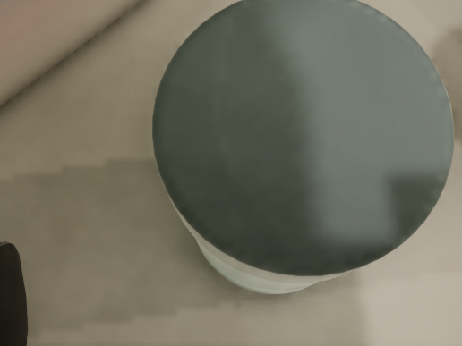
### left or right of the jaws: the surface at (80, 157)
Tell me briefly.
The surface at (80, 157)? left.

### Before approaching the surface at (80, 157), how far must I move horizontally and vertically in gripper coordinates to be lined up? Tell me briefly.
Move the gripper 4.3 cm left and 1.3 cm down.

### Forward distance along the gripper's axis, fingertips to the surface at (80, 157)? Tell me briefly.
8.0 cm along the approach axis.

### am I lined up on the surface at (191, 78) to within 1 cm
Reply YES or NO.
NO.

